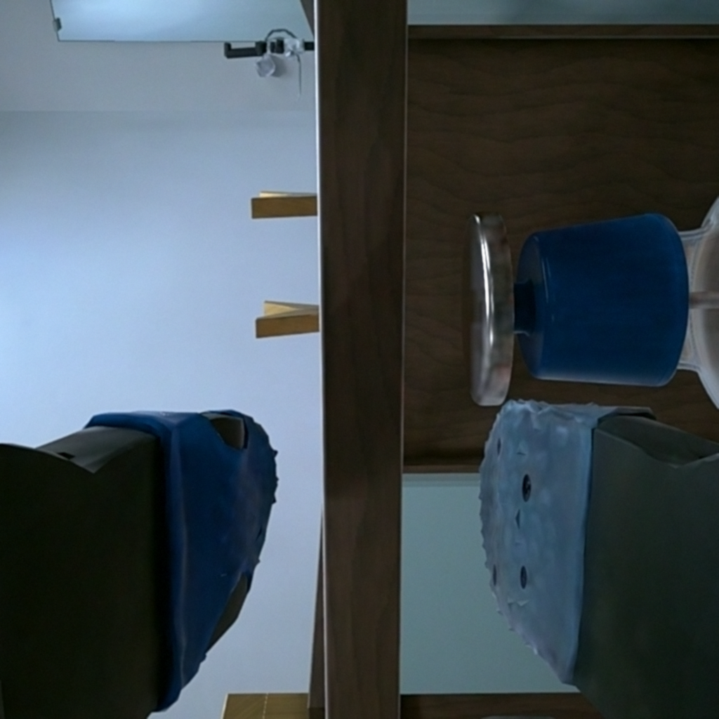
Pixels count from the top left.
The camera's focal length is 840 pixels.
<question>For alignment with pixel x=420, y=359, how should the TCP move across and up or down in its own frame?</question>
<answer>1.8cm right, 2.7cm down.</answer>
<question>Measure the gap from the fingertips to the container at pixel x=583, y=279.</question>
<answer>8.9cm.</answer>
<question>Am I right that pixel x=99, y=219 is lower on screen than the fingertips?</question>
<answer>No.</answer>
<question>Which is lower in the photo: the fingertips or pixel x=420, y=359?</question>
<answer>The fingertips.</answer>
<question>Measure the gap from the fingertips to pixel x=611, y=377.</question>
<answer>9.7cm.</answer>
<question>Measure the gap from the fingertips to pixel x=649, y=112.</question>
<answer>18.3cm.</answer>
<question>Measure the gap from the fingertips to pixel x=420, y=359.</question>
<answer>15.6cm.</answer>
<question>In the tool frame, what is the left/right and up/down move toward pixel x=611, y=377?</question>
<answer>5.7cm right, 1.1cm down.</answer>
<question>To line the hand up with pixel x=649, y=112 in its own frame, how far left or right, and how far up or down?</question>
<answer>8.6cm right, 5.0cm up.</answer>
